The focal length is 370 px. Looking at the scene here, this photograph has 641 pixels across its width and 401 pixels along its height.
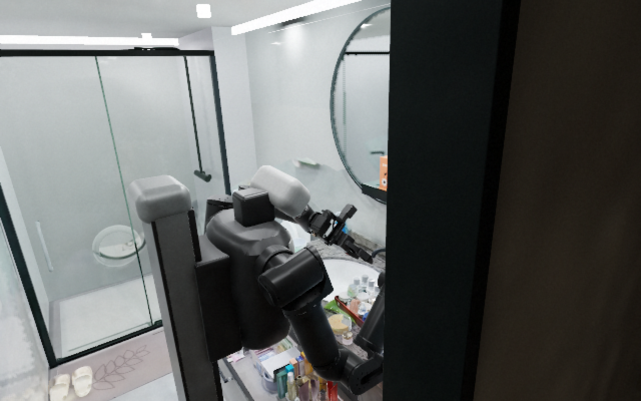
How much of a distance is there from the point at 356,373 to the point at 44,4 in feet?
6.272

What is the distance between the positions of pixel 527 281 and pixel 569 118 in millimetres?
273

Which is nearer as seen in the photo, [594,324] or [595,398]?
[594,324]

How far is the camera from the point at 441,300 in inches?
22.31

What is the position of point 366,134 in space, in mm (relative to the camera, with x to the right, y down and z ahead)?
(211, -304, 1730)

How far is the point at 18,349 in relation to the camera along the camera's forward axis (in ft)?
5.861

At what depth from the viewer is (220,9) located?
1.866 m

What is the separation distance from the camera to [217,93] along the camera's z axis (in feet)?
8.445

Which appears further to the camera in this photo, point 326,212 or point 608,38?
point 326,212

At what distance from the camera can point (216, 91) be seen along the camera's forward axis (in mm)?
2567

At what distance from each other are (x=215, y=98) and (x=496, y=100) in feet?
7.877

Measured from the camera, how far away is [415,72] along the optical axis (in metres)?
0.518

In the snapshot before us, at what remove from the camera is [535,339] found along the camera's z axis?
725 millimetres

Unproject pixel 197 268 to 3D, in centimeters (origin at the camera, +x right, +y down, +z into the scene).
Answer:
(-28.2, 15.6, 86.0)

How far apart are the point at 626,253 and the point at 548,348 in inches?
14.77

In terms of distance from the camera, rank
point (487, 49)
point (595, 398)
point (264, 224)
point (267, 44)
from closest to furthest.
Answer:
point (487, 49) < point (264, 224) < point (595, 398) < point (267, 44)

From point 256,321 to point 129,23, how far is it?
2077 millimetres

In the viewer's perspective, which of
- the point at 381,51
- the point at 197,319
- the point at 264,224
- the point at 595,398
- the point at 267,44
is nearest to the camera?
the point at 197,319

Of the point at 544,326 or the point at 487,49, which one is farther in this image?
the point at 544,326

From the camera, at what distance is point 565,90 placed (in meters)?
0.553

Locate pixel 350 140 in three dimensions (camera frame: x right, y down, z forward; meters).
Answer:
(0.145, -0.293, 1.837)

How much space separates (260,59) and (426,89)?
2178 millimetres

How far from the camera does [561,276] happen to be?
2.371 ft
